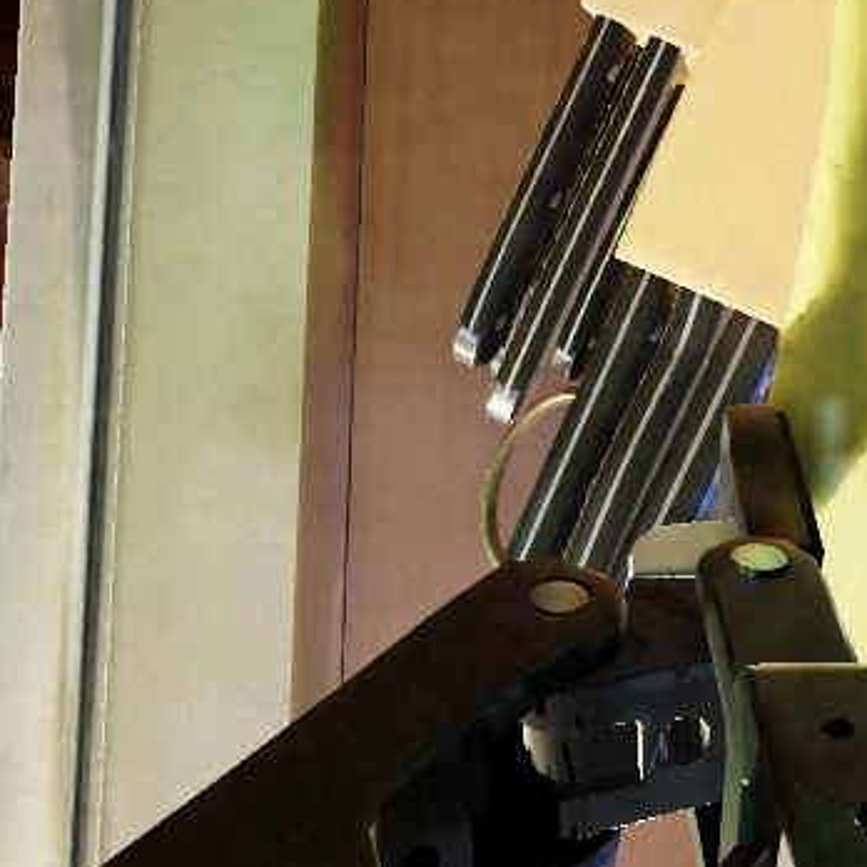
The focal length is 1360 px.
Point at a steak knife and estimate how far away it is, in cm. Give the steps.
Position in the image: (492, 307)
Opposite edges: (467, 363), (616, 20)
Size in pixels = √((616 - 467)² + (363 - 20)²) = 374 px
Physical size ≈ 10.4 cm
Distance from the camera = focal length × physical size / size in pixels = 1360 × 10.4 / 374 = 37.8 cm
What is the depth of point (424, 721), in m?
0.101
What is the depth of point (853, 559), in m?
0.170
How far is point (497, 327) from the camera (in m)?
0.385
